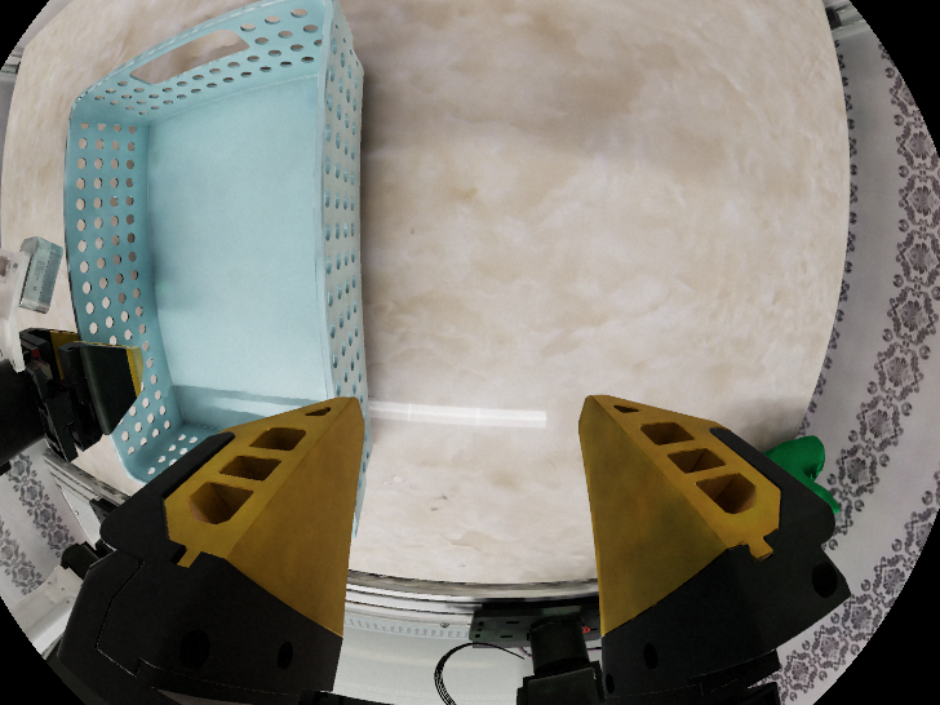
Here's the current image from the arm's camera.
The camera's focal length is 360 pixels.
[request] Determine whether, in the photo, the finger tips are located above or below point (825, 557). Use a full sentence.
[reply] The finger tips appear above point (825, 557) in the photo.
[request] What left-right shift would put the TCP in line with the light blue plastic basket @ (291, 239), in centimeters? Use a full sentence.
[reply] Taken left-right from the claw, the light blue plastic basket @ (291, 239) is located 11.4 cm left.
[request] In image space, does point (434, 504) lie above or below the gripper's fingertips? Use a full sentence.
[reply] Point (434, 504) appears below the gripper's fingertips in the frame.
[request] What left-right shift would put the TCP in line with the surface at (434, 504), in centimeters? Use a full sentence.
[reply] Taken left-right from the claw, the surface at (434, 504) is located 2.1 cm left.
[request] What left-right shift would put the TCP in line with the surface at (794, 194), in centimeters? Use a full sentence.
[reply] Taken left-right from the claw, the surface at (794, 194) is located 27.7 cm right.
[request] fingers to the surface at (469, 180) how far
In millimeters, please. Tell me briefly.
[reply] The surface at (469, 180) lies roughly 157 mm from the fingertips.
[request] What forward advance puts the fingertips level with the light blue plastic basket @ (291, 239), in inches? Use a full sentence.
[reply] Depth-wise, along the approach, the light blue plastic basket @ (291, 239) lies in front of the fingers by 5.6 in.
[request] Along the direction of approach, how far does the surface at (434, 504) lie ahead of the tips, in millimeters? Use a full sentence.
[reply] Depth-wise, along the approach, the surface at (434, 504) lies in front of the fingers by 85 mm.
